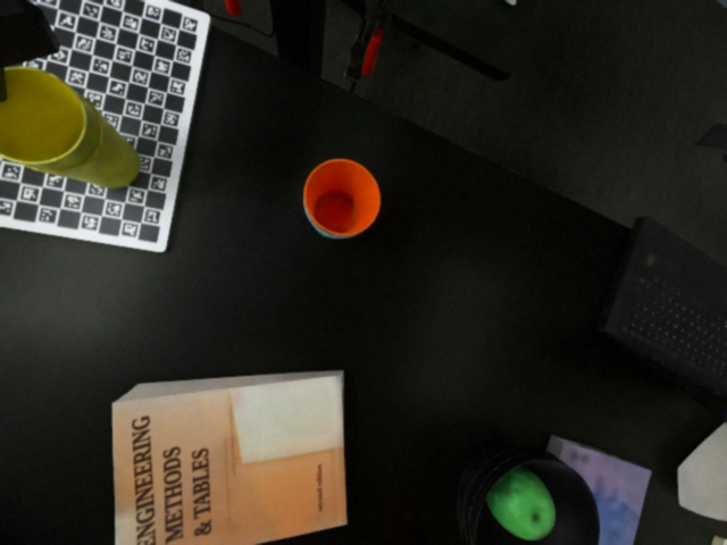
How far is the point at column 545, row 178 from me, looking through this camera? About 133 centimeters.
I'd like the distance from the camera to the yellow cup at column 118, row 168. About 29 centimeters.
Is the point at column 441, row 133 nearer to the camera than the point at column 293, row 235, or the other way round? The point at column 293, row 235.
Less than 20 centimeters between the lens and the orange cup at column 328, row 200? Nope.
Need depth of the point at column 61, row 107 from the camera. About 26 centimeters.
